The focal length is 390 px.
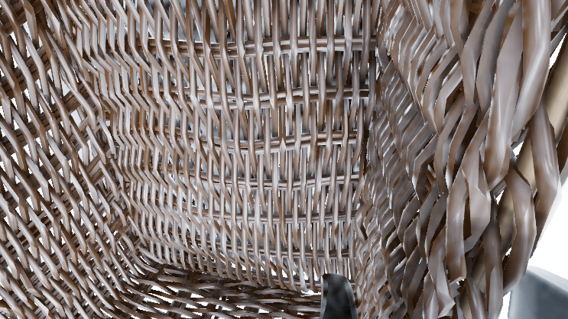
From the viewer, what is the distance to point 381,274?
5.21 inches

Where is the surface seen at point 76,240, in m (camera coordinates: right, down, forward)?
(-0.107, 0.042, 0.202)

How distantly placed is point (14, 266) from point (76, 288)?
0.127ft

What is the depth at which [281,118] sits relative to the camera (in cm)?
16.0

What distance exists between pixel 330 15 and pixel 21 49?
0.124 metres

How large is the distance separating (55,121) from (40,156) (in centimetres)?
1.7

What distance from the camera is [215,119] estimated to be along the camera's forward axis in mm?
163

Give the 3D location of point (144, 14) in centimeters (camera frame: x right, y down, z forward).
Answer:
(-5.2, -5.4, 14.6)

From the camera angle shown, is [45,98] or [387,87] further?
[45,98]

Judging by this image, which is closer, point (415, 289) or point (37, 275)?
point (415, 289)

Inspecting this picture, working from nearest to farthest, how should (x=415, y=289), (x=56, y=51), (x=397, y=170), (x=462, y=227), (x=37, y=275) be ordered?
1. (x=462, y=227)
2. (x=415, y=289)
3. (x=397, y=170)
4. (x=56, y=51)
5. (x=37, y=275)

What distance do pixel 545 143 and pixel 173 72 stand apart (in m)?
0.134

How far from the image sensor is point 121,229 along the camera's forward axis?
22.3 centimetres

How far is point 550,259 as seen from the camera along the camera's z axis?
192 millimetres

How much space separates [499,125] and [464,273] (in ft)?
0.108

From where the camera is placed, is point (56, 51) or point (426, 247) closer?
point (426, 247)

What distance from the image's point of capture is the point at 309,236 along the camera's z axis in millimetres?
195

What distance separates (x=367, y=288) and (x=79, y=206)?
14.5 centimetres

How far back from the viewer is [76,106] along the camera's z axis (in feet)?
0.592

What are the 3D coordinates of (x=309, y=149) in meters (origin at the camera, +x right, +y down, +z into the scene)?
(0.012, -0.005, 0.187)

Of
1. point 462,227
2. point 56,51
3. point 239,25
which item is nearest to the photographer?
point 462,227

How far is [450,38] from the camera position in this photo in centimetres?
7.7

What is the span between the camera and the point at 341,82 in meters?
0.150
